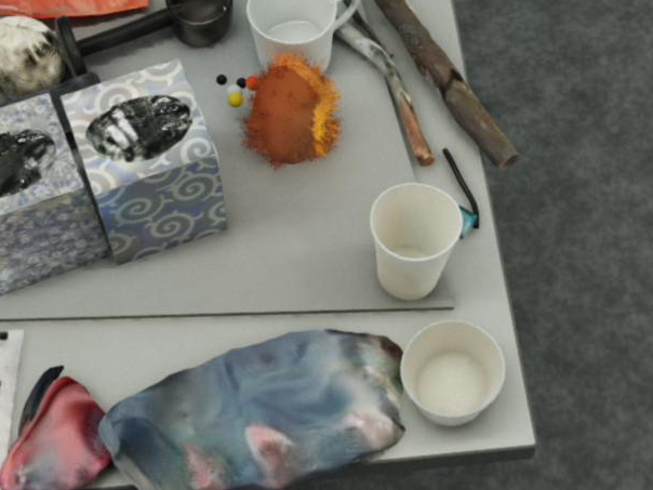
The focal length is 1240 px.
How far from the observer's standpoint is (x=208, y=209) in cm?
112.8

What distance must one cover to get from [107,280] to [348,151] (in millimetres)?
264

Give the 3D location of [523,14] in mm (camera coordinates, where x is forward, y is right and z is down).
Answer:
(2234, 356, -416)

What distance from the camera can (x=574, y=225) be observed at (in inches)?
79.37

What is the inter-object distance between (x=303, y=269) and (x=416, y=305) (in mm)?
111

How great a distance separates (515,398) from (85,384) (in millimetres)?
382

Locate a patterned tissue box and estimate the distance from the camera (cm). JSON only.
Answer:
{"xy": [15, 196], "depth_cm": 105.1}

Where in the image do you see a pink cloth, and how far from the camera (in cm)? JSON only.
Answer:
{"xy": [66, 420], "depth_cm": 106.3}

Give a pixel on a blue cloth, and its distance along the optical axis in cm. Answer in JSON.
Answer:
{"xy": [160, 428], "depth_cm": 103.7}

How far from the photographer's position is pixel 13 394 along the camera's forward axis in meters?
1.10

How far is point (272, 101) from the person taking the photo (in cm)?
115.3

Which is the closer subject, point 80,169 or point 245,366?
point 245,366

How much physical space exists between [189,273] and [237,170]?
0.12 metres

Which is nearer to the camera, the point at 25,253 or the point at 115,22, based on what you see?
the point at 25,253

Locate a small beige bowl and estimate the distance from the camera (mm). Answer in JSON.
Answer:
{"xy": [450, 359], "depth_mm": 1096}

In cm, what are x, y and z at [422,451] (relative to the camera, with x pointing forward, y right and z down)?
(106.3, 8.2, 17.8)

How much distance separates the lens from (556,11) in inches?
87.97

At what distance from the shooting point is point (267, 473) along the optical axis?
1027 mm

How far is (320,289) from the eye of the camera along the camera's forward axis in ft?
3.73

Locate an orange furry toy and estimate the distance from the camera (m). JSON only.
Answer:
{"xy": [285, 118], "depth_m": 1.148}

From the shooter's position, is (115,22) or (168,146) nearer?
(168,146)

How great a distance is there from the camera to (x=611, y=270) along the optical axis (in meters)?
1.97
